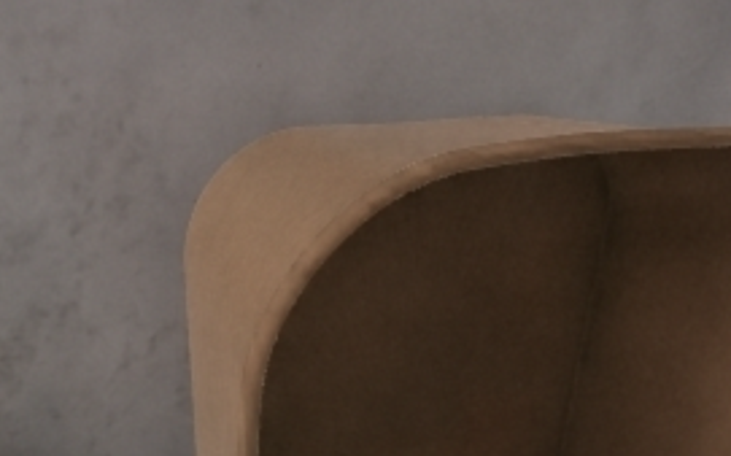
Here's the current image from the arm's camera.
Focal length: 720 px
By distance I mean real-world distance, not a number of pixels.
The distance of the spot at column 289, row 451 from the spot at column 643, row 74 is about 0.151 m.
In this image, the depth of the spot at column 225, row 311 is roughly 0.104 m.
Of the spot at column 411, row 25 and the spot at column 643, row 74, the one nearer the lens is the spot at column 411, row 25.
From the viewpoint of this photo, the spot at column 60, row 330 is 0.170 m away.
